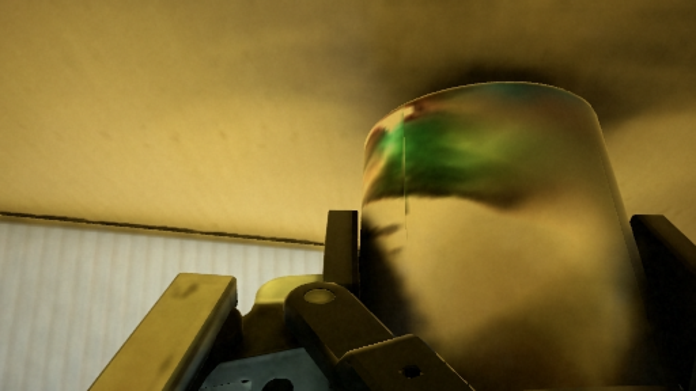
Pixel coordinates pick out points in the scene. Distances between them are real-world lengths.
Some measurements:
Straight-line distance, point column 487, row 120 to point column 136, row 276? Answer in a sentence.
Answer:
In the real scene, point column 487, row 120 and point column 136, row 276 are separated by 17.5 cm, point to point.
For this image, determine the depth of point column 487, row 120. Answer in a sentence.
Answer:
Measured from the camera, point column 487, row 120 is 14.0 cm away.
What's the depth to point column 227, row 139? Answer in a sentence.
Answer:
From the look of it, point column 227, row 139 is 19.9 cm from the camera.
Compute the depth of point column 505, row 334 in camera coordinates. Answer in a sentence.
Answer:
Seen from the camera, point column 505, row 334 lies at a depth of 12.2 cm.
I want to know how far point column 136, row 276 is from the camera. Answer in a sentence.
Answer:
The camera sees point column 136, row 276 at a depth of 27.1 cm.
